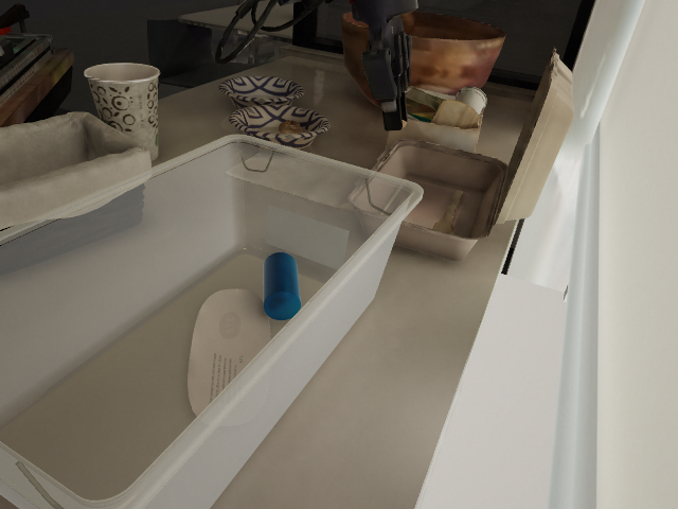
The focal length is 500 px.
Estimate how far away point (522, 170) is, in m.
0.451
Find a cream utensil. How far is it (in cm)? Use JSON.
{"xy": [438, 226], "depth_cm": 59.0}
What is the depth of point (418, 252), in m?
0.547
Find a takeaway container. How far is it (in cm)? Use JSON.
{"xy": [436, 163], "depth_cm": 70.1}
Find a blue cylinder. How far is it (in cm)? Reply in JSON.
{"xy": [280, 295], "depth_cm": 41.7}
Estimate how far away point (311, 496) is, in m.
0.306
